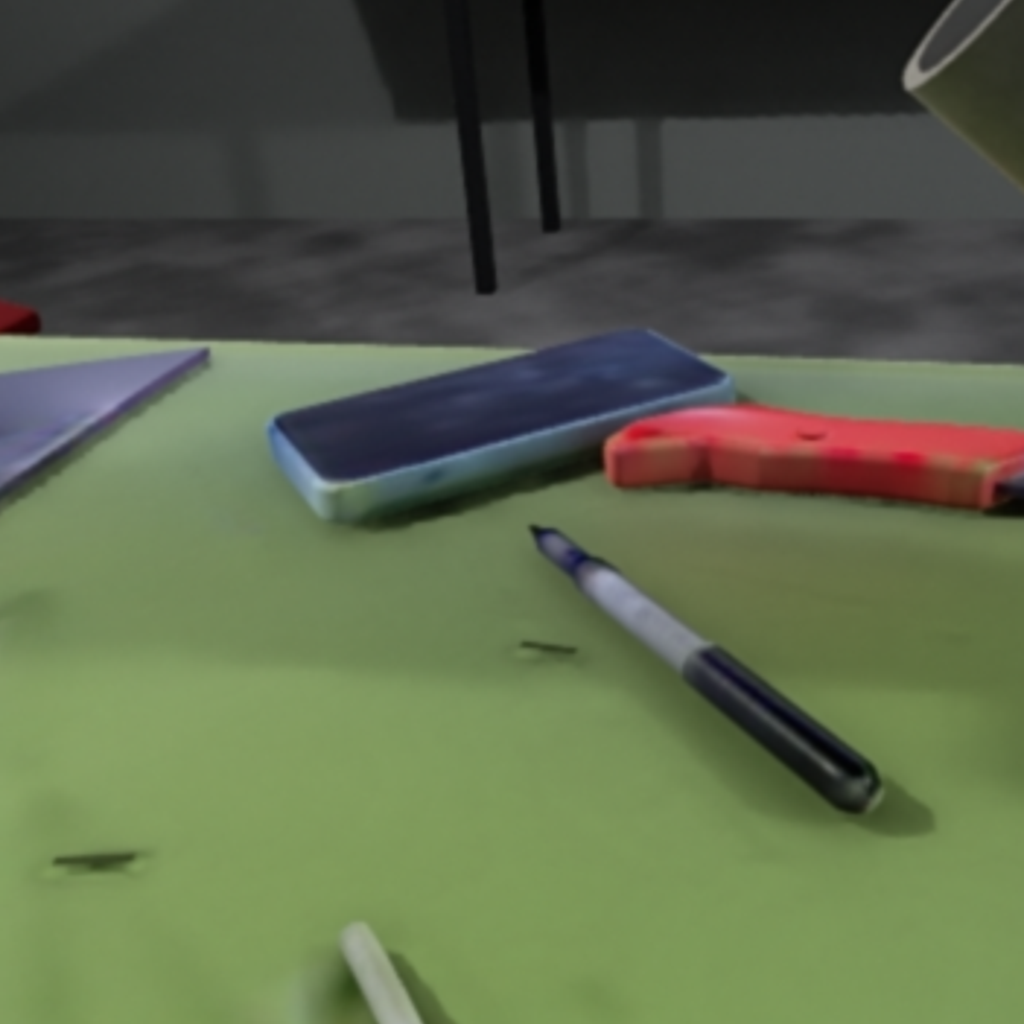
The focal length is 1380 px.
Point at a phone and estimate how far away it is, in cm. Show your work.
Location: (380, 462)
Endpoints: (289, 475), (720, 367)
Size in the image = sqrt((720 - 289)^2 + (475 - 367)^2) = 444 px
True size ≈ 15.4 cm
Depth = focal length * true size / size in the image = 1380 * 15.4 / 444 = 47.9 cm
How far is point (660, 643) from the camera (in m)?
0.342
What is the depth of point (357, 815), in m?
0.306
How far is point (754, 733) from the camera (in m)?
0.309
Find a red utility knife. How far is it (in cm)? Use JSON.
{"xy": [704, 450], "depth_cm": 43.0}
